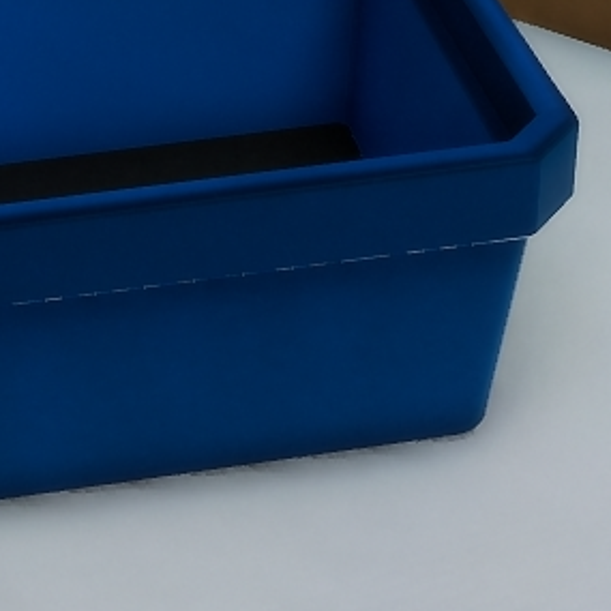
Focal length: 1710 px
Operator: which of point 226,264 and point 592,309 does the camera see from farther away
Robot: point 592,309
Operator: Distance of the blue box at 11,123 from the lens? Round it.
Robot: roughly 32 cm
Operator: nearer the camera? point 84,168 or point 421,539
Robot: point 421,539
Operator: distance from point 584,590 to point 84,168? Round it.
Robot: roughly 13 cm
